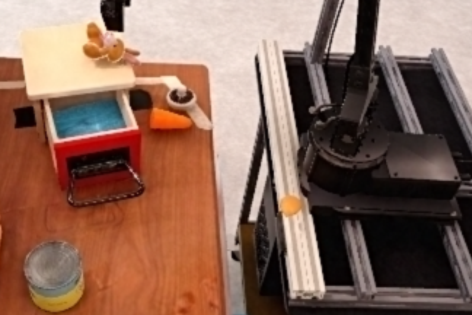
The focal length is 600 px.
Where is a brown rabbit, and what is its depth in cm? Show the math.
Pixel: (99, 47)
Endpoints: (87, 37), (135, 65)
Size in pixels = √((135 − 87)² + (65 − 37)²) = 56 px
Real size ≈ 7.8 cm
Distance = focal length × real size / size in pixels = 600 × 7.8 / 56 = 83.6 cm
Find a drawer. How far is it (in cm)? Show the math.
Pixel: (108, 158)
Endpoints: (52, 155), (141, 138)
Size in pixels = √((141 − 52)² + (155 − 138)²) = 91 px
Real size ≈ 11.7 cm
Distance = focal length × real size / size in pixels = 600 × 11.7 / 91 = 77.1 cm
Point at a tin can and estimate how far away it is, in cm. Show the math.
Pixel: (51, 280)
Endpoints: (49, 240), (58, 311)
Size in pixels = √((58 − 49)² + (311 − 240)²) = 72 px
Real size ≈ 8.3 cm
Distance = focal length × real size / size in pixels = 600 × 8.3 / 72 = 69.2 cm
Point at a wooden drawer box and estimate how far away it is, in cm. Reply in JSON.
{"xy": [50, 75], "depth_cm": 83.6}
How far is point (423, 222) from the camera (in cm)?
79.3
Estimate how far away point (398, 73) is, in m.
1.01
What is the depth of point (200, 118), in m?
0.94
